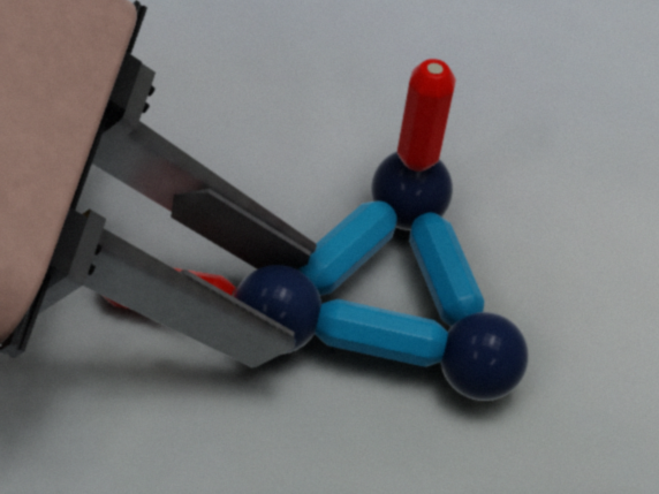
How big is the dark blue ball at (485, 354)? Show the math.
True size ≈ 3.3 cm
Edge pixels: (474, 399), (496, 314)
Apparent size = √((496 − 474)² + (399 − 314)²) = 88 px
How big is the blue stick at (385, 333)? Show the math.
True size ≈ 4.9 cm
Edge pixels: (318, 319), (445, 347)
Apparent size = √((445 − 318)² + (347 − 319)²) = 130 px
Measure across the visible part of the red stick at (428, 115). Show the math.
True size ≈ 1.7 cm
Edge pixels: (404, 110), (447, 119)
Apparent size = √((447 − 404)² + (119 − 110)²) = 44 px
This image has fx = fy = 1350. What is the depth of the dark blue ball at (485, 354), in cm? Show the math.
Depth = focal length × true size ÷ apparent size = 1350 × 3.3 ÷ 88 = 50.6 cm
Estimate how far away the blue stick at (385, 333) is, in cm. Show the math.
Depth = focal length × true size ÷ apparent size = 1350 × 4.9 ÷ 130 = 50.9 cm
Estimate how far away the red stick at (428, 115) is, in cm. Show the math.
Depth = focal length × true size ÷ apparent size = 1350 × 1.7 ÷ 44 = 52.2 cm
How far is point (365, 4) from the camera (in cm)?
63.9
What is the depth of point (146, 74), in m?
0.477
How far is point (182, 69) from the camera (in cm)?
59.4
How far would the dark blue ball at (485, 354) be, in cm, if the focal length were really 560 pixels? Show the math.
Depth = focal length × true size ÷ apparent size = 560 × 3.3 ÷ 88 = 21.0 cm
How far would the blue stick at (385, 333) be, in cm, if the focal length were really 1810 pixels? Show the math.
Depth = focal length × true size ÷ apparent size = 1810 × 4.9 ÷ 130 = 68.2 cm
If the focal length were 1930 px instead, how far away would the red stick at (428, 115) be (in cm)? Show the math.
Depth = focal length × true size ÷ apparent size = 1930 × 1.7 ÷ 44 = 74.6 cm
